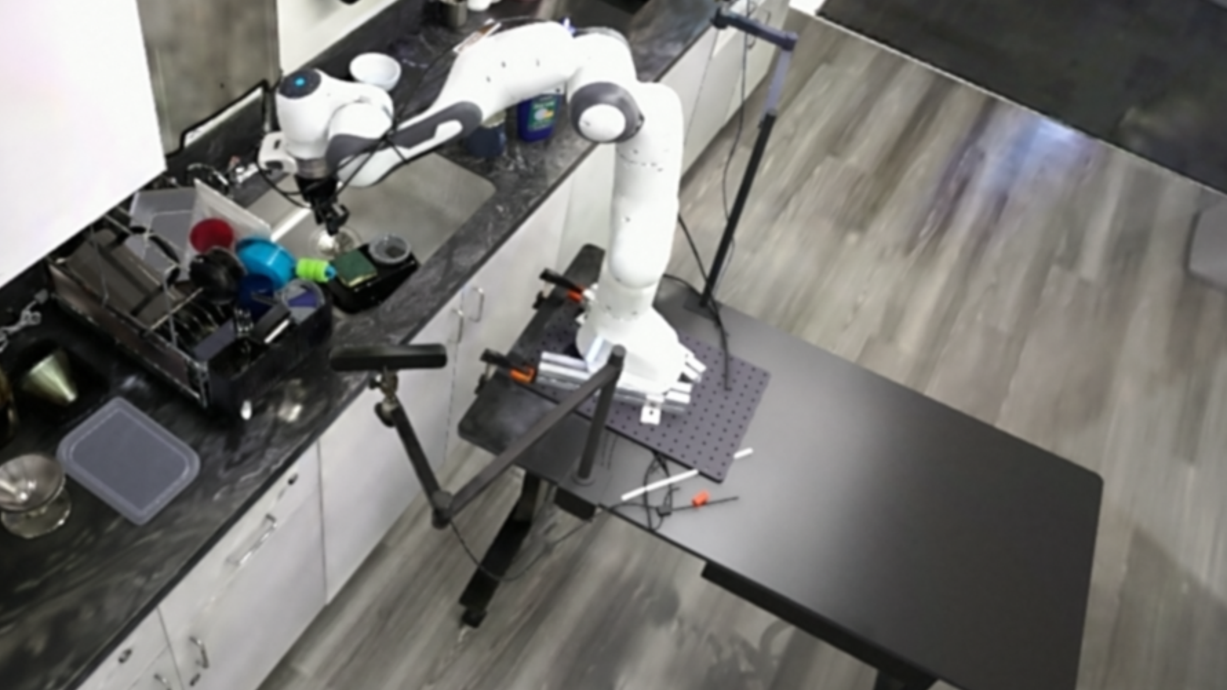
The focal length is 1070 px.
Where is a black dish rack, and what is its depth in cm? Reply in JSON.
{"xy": [95, 313], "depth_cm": 189.7}
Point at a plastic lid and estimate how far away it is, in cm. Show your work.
Position in the image: (115, 460)
Endpoints: (100, 496), (155, 422)
Size in pixels = √((155 − 100)² + (496 − 422)²) = 92 px
Real size ≈ 15.5 cm
Distance = focal length × real size / size in pixels = 1070 × 15.5 / 92 = 180.3 cm
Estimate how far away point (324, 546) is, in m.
2.274
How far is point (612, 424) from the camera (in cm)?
208.6
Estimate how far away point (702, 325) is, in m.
2.314
